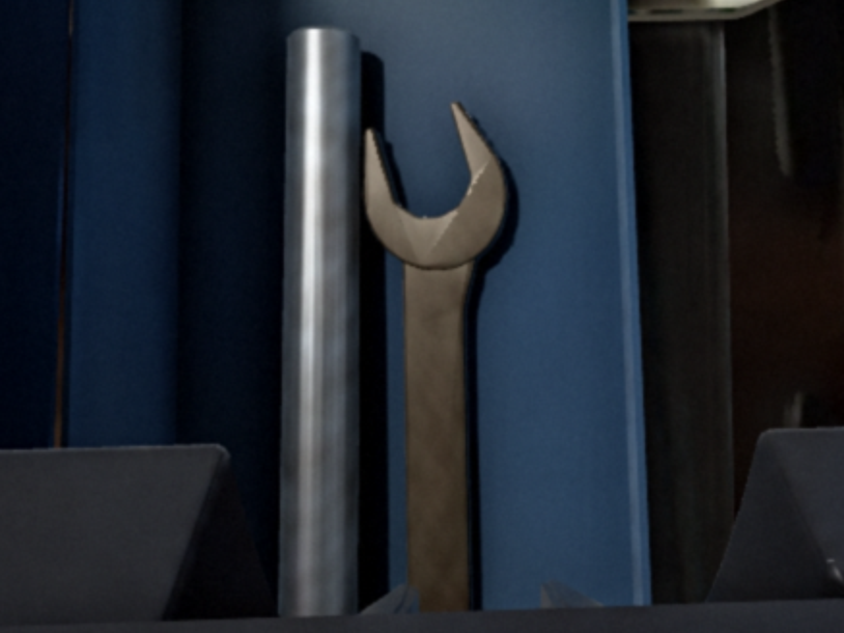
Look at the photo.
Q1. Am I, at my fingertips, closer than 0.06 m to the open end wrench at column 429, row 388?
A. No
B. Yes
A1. B

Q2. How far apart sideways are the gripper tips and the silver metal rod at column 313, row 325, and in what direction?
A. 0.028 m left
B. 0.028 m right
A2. A

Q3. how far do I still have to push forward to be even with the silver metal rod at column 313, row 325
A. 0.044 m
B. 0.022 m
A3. A

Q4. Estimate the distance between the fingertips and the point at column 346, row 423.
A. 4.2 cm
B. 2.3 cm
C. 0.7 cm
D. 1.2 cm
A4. A

